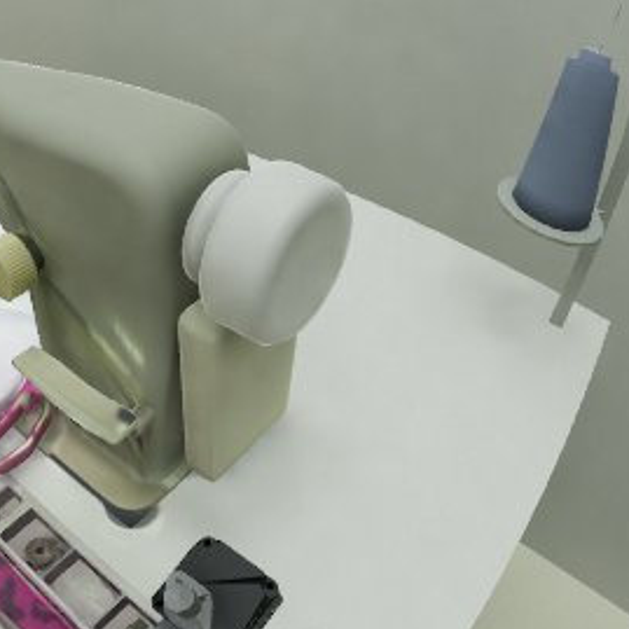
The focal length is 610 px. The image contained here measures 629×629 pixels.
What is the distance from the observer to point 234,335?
0.305 meters

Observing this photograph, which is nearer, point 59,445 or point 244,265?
point 244,265

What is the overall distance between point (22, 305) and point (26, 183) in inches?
7.81

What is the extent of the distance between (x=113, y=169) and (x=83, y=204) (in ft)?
0.114

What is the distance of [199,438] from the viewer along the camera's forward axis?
1.155 feet

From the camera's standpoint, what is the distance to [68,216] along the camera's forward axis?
0.291 meters

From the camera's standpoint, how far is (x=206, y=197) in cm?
26.5

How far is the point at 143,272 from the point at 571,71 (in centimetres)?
31.0

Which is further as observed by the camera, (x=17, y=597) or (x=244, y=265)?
(x=17, y=597)

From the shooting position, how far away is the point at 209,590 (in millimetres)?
142

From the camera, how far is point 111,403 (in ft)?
1.085

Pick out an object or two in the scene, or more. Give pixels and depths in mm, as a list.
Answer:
- white sewing machine handwheel (300, 234): 252 mm
- thread cone (571, 153): 392 mm

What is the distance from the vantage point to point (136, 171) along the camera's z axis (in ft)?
0.839

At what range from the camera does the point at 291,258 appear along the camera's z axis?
0.838 feet

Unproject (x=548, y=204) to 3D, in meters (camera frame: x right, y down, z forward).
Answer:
(0.172, -0.080, 0.418)

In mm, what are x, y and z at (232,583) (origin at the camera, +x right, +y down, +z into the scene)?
(-19, 68, 143)

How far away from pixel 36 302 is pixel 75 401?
83 mm

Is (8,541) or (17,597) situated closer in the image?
(17,597)
